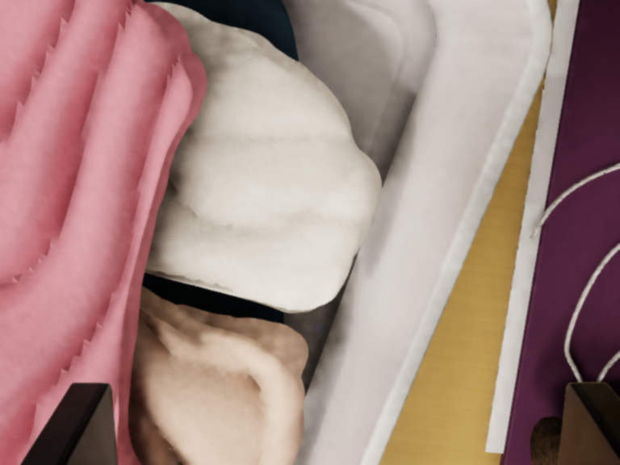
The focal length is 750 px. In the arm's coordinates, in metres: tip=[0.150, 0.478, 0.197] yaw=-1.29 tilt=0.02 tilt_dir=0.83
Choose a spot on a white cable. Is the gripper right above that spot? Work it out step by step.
White cable: pixel (571, 363)
Going straight down, the gripper lands at: (326, 207)
Offset right in the picture ≈ 0.126 m
Offset up in the picture ≈ -0.098 m
Picture right, in the arm's axes = (cos(yaw), sin(yaw)) = (cos(-1.29), sin(-1.29)) = (0.277, -0.961)
Picture up, in the arm's axes = (-sin(yaw), cos(yaw)) = (0.961, 0.277)
Move = offset right · picture right + offset up · picture up = 0.126 · (0.277, -0.961) + (-0.098) · (0.961, 0.277) = (-0.059, -0.148) m
New position = tip + move = (0.150, 0.478) + (-0.059, -0.148) = (0.091, 0.330) m
Length of the move = √((-0.059)² + (-0.148)²) = 0.159 m
Lined up (within 0.02 m)? 0.159 ≥ 0.02, so no
